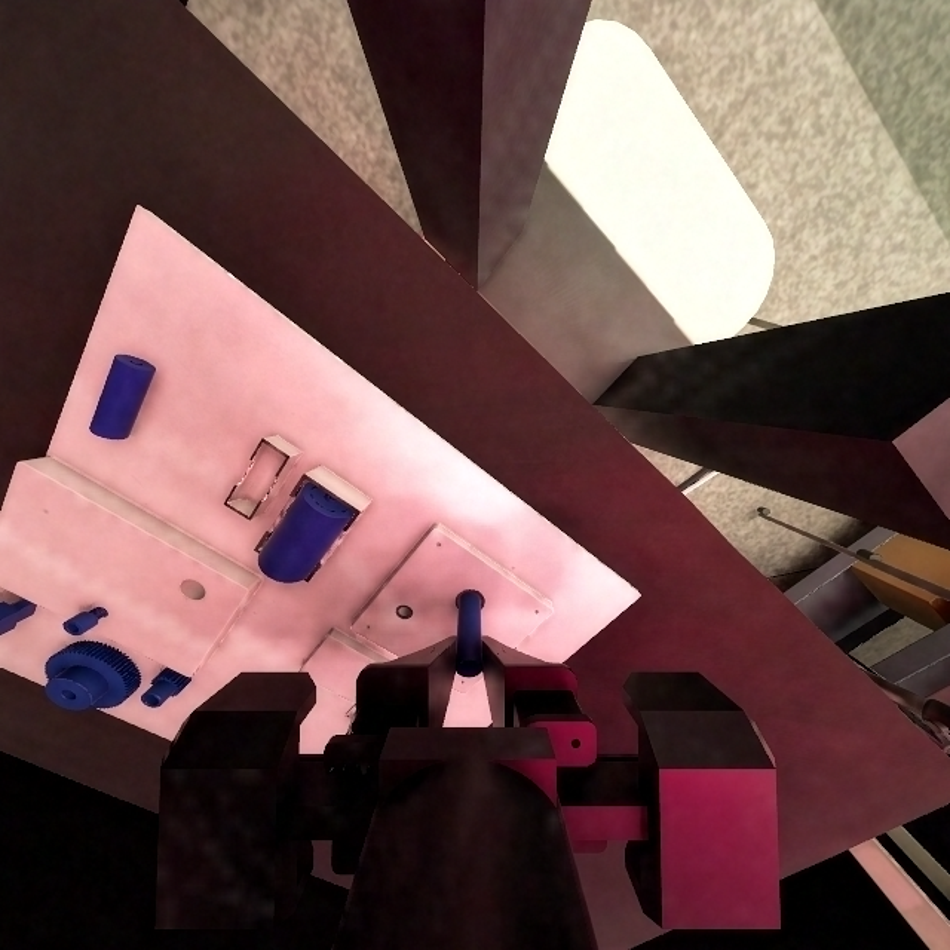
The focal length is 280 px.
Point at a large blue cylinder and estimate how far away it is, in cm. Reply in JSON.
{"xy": [300, 551], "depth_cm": 16.3}
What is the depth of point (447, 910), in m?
0.049
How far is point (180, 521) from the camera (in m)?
0.193
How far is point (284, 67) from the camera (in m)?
0.709
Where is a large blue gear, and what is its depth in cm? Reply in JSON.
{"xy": [83, 674], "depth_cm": 21.4}
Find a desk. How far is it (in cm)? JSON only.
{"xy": [895, 878], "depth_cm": 72.5}
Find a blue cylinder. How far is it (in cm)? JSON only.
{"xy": [466, 649], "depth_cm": 16.3}
